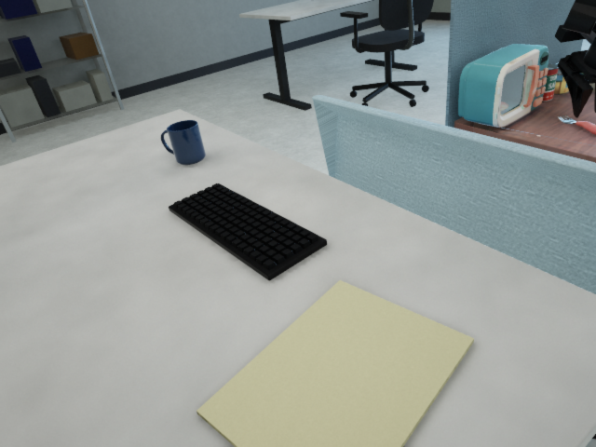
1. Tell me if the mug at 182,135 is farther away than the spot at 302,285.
yes
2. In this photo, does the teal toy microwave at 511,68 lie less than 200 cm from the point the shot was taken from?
yes
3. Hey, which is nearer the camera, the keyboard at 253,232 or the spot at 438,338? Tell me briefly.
the spot at 438,338
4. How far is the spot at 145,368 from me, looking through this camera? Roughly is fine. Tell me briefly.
Close to 60 cm.
